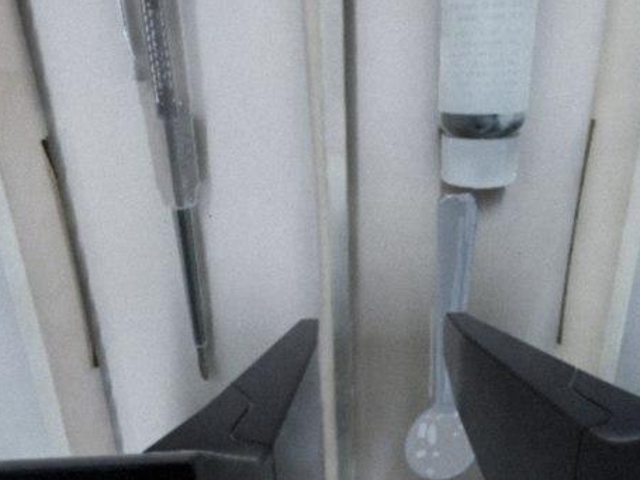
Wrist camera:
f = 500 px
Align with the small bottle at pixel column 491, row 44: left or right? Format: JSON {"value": "right"}
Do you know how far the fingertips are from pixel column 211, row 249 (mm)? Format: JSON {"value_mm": 77}
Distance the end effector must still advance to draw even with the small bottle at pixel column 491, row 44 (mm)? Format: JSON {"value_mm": 34}
